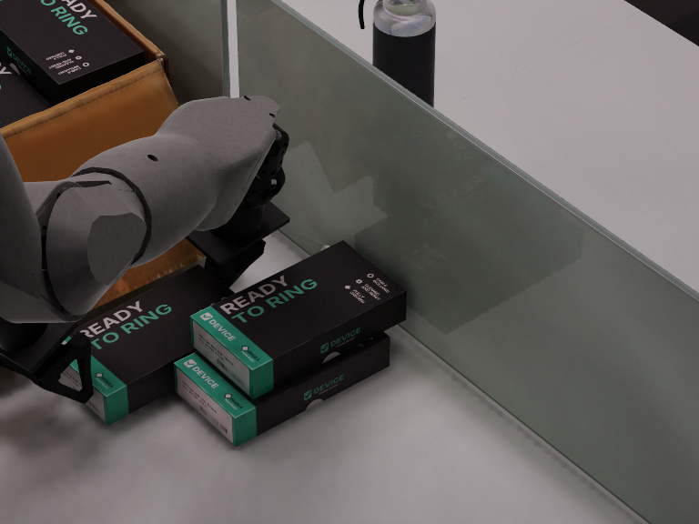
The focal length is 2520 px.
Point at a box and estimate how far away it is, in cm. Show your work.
Pixel: (248, 323)
Endpoints: (211, 362), (384, 272)
Size in the image = √((384 - 211)² + (362 - 272)²) = 195 px
Actual size ≈ 20.4 cm
Distance from the camera = focal length × actual size / size in the image = 2520 × 20.4 / 195 = 263.6 cm
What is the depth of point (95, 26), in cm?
270.9
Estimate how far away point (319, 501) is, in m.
2.449
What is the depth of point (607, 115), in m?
2.937
